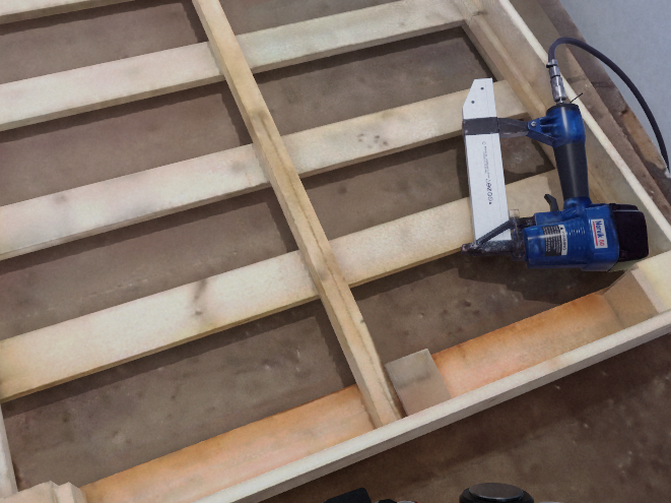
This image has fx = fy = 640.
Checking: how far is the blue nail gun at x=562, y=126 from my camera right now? 107.5 cm
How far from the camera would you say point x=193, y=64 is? 116.7 cm
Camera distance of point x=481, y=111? 111.1 cm
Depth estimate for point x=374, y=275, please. 100.4 cm
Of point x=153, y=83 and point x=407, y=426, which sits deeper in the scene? Point x=153, y=83
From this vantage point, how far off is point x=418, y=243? 104.2 cm
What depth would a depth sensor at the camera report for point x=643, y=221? 99.4 cm
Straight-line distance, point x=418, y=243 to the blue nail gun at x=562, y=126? 31.0 cm
